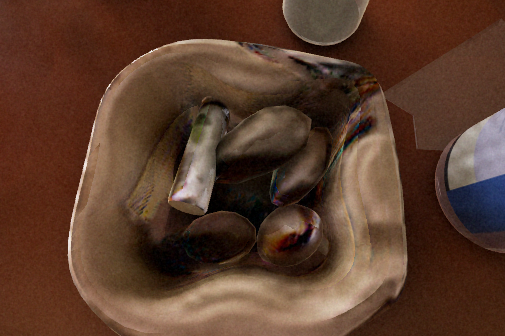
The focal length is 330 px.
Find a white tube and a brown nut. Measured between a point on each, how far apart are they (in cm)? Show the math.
White tube: pixel (198, 151), depth ≈ 12.6 cm
Brown nut: pixel (292, 230), depth ≈ 12.7 cm
Offset in the image plane ≈ 4.7 cm
Depth offset = 12.7 - 12.6 = 0.1 cm
Total distance = √(offset in the image plane² + depth offset²) = √(4.7² + 0.1²) = 4.7 cm
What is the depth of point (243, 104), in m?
0.140
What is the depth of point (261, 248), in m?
0.132
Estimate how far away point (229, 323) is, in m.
0.100
